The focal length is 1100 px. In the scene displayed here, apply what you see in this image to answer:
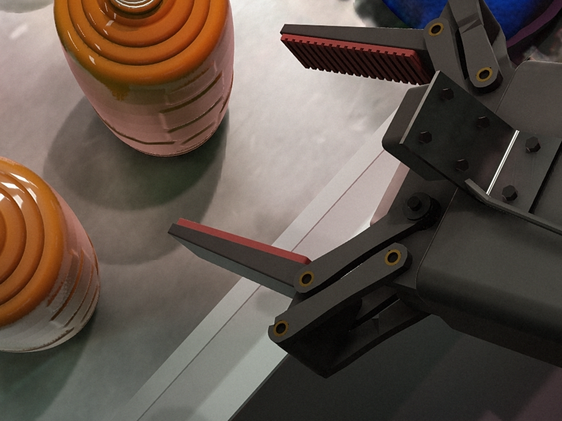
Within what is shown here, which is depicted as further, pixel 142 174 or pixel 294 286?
pixel 142 174

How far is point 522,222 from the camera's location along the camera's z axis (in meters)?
0.339

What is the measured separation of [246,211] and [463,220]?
317 millimetres

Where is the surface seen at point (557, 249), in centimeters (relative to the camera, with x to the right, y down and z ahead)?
(8.3, 1.2, 32.8)

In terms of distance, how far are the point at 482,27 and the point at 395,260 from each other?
0.094m

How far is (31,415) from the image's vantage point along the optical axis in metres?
0.632

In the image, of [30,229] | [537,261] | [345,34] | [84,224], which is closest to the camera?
[537,261]

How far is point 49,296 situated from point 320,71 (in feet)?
0.834

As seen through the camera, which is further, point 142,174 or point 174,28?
point 142,174

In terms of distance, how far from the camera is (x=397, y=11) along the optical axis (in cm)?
64.1

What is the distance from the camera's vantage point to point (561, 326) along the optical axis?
317 millimetres

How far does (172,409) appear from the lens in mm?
627

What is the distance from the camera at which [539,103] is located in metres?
0.359

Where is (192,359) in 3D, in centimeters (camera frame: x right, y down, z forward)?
(-5.1, 8.7, 64.0)

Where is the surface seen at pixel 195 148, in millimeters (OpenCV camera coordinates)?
(-52, -37, 664)

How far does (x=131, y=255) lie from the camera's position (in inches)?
25.67

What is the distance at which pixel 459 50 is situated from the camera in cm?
41.0

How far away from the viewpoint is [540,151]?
1.131 feet

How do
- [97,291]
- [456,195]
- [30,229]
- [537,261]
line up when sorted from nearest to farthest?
[537,261] < [456,195] < [30,229] < [97,291]

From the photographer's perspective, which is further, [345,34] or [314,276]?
[345,34]

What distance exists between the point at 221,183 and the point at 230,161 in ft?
0.048

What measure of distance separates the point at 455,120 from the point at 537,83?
3.9cm

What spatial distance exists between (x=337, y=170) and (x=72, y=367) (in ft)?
0.641
